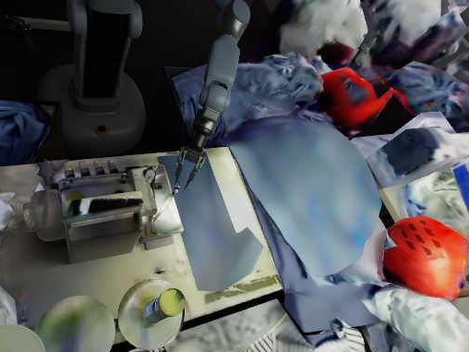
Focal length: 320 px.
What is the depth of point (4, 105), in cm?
126.2
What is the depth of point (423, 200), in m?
1.408
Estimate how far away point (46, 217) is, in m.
0.787
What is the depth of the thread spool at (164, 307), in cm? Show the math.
Actual span ≈ 4.1 cm
Edge pixels: (157, 297), (170, 316)
Apparent span = sqrt((170 - 157)^2 + (316 - 297)^2) = 23 px
Distance = focal length * actual span / apparent span = 320 * 4.1 / 23 = 57.0 cm
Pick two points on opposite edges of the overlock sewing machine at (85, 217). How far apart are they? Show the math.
Actual span ≈ 29.9 cm
Edge pixels: (35, 227), (156, 204)
Apparent span = sqrt((156 - 35)^2 + (227 - 204)^2) = 123 px
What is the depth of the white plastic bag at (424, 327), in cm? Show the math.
Actual span ≈ 17.7 cm
Edge pixels: (414, 343), (445, 298)
Apparent span = sqrt((445 - 414)^2 + (343 - 298)^2) = 55 px
Distance = focal length * actual span / apparent span = 320 * 17.7 / 55 = 103.0 cm
